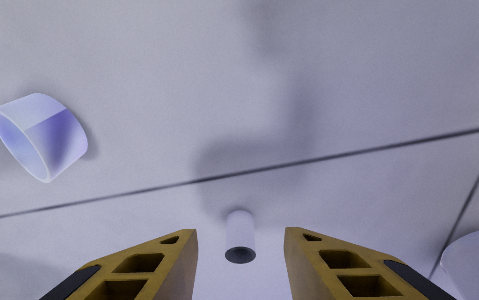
the bottle cap at pixel (57,132) observed depth (inches): 3.6
the cylindrical cap at pixel (242,235) width (inches): 0.6
lens-to-cylindrical cap at pixel (242,235) distance (inches): 4.7
